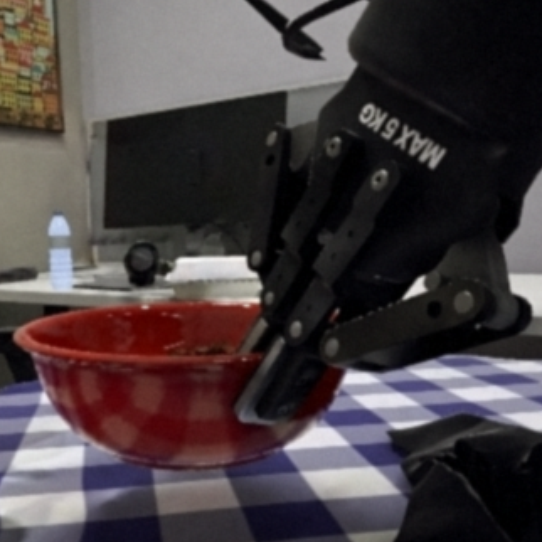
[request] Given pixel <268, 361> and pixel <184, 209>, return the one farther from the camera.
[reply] pixel <184, 209>
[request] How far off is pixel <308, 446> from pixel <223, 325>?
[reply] ~108mm
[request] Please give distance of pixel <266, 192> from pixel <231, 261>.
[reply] ~1032mm
